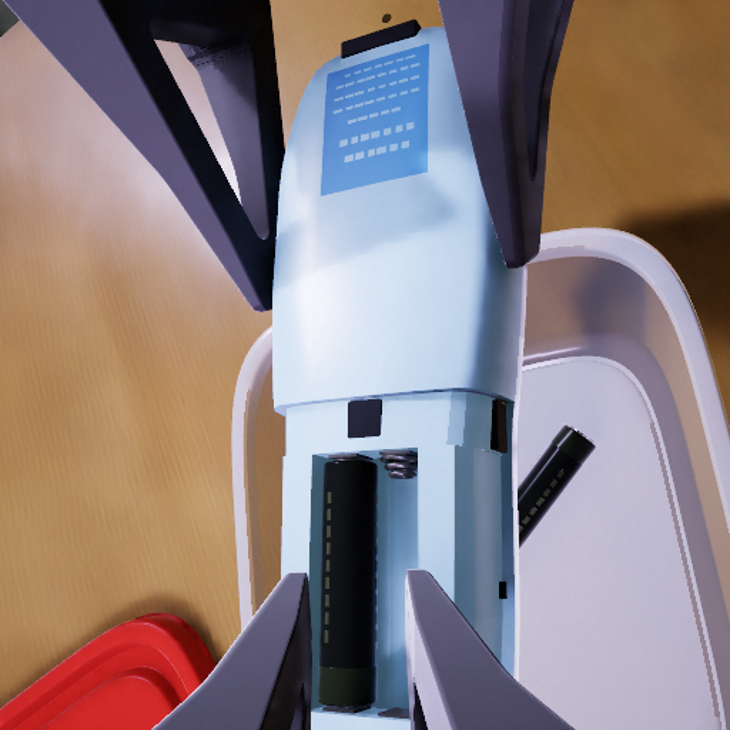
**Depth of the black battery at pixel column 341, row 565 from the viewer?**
about 14.2 cm

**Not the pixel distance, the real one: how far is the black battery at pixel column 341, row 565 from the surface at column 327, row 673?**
about 1.8 cm

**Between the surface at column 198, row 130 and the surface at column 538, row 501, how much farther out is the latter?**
about 5.1 cm

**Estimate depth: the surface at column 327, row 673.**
about 13.8 cm

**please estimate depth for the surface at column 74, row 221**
about 33.0 cm

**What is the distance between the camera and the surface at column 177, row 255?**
about 30.0 cm

